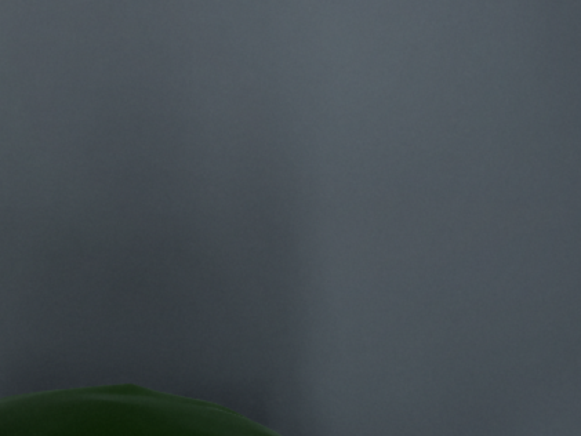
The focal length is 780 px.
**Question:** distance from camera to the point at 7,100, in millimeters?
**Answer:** 106 millimeters

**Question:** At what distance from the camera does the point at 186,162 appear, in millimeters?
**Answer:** 112 millimeters

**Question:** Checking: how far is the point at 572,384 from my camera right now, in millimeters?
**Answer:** 130 millimeters

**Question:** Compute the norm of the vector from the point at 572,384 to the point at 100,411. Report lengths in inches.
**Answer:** 3.3 inches

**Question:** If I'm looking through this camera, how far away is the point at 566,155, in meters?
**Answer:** 0.119 meters

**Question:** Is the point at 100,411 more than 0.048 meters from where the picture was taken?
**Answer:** yes

